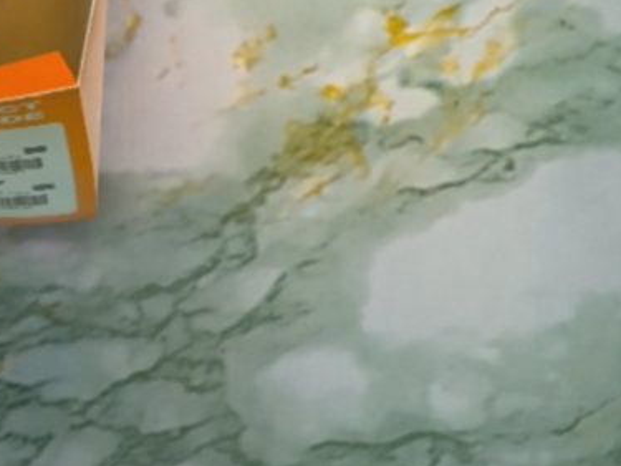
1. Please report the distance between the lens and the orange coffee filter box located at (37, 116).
about 1.12 m
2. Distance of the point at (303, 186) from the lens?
about 1.22 m
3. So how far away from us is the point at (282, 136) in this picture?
about 1.22 m
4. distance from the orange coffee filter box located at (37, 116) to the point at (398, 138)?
about 0.14 m
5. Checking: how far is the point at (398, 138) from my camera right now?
about 1.22 m
